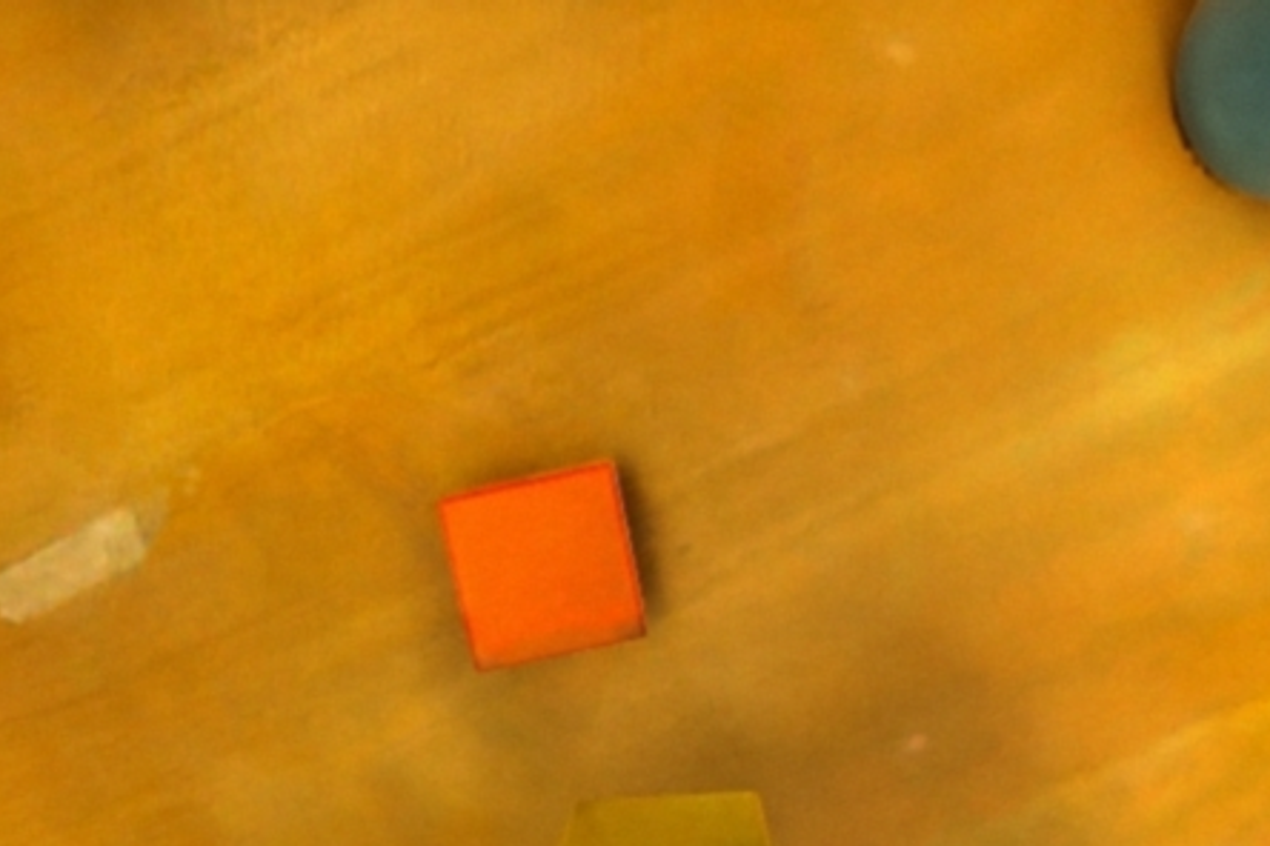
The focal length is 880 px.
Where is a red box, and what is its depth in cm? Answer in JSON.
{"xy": [556, 524], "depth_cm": 17.9}
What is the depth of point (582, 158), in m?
0.200
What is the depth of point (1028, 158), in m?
0.200
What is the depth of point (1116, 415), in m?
0.207
